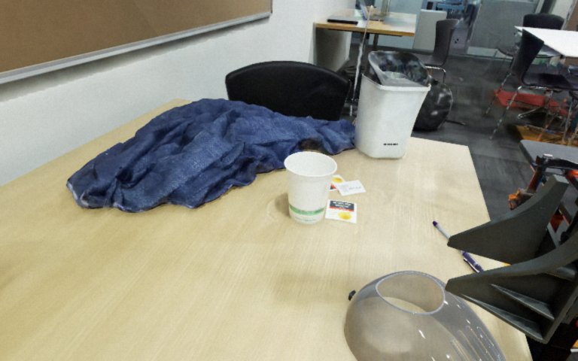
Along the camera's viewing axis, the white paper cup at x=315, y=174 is 650 millimeters out.
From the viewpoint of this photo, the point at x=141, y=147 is 713 millimeters away.
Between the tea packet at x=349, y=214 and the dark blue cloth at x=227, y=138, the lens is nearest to the tea packet.
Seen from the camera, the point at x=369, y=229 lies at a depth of 625 millimeters.
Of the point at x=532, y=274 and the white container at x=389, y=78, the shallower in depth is the point at x=532, y=274.
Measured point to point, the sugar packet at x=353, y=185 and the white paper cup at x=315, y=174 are 127 millimeters apart.
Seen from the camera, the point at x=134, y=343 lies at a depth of 415 millimeters.
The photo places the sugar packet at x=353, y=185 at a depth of 740 millimeters.
